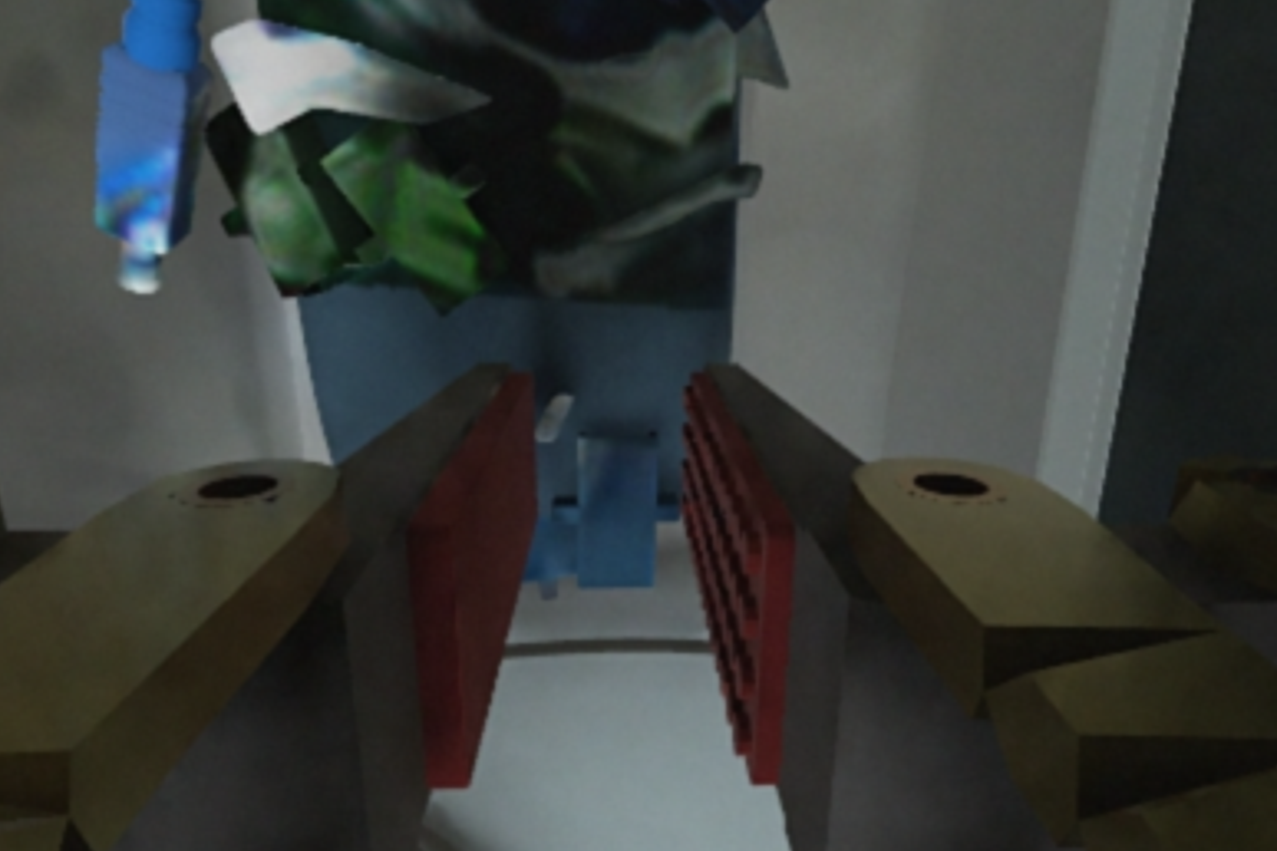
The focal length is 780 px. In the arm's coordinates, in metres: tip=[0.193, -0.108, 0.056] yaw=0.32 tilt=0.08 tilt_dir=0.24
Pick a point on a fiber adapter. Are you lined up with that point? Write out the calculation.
Fiber adapter: at (615, 489)
Going straight down, the gripper lands at: (600, 417)
Error right in the picture ≈ 0.002 m
Error up in the picture ≈ -0.011 m
Picture right, in the arm's axes = (cos(yaw), sin(yaw)) = (cos(0.32), sin(0.32)) = (0.949, 0.315)
Picture up, in the arm's axes = (-sin(yaw), cos(yaw)) = (-0.315, 0.949)
Move = error right · picture right + error up · picture up = 0.002 · (0.949, 0.315) + (-0.011) · (-0.315, 0.949) = (0.005, -0.010) m
Target = tip + move = (0.193, -0.108) + (0.005, -0.010) = (0.198, -0.118) m
Distance to move = √(0.005² + (-0.010)²) = 0.011 m
Lined up (within 0.02 m)? 0.011 < 0.02, so yes
